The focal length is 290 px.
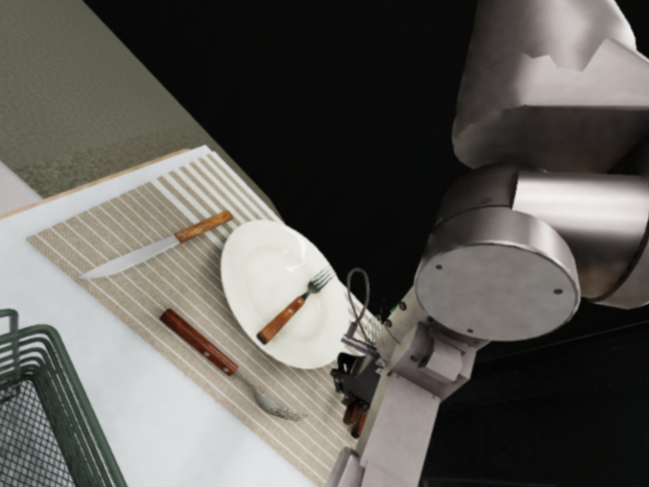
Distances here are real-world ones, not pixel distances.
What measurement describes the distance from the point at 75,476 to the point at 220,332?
0.554 ft

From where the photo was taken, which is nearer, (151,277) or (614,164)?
(614,164)

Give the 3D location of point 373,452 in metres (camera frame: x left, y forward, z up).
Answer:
(-0.026, 0.161, -0.123)

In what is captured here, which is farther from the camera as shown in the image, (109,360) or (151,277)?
(151,277)

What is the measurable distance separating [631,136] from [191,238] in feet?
1.136

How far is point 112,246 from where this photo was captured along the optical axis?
0.848ft

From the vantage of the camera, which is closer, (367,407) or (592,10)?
(592,10)

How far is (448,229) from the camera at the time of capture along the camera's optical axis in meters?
0.150

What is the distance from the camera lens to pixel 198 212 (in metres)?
0.368

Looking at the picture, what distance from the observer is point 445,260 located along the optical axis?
0.139 metres

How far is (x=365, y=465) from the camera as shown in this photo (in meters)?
0.156

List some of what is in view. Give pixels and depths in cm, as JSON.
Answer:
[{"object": "fork", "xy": [275, 322], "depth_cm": 31.5}, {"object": "steak knife", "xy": [220, 217], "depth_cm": 37.7}]

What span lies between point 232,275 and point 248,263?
0.176 ft

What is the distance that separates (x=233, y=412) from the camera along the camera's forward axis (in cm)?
25.8

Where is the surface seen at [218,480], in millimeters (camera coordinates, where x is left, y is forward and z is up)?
(95, 218, -209)

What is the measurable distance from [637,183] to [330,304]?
33.9 centimetres

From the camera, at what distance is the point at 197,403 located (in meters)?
0.241

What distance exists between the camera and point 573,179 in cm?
14.5
